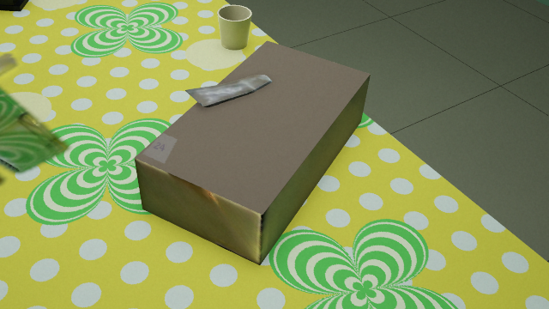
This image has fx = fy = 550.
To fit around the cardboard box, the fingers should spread 14.4cm.
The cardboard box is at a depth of 49.1cm.
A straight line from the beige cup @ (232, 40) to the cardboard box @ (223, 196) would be 37.3cm long.
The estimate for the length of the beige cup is 6.8cm.
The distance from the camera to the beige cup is 80.2cm.
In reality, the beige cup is 4.5cm wide.
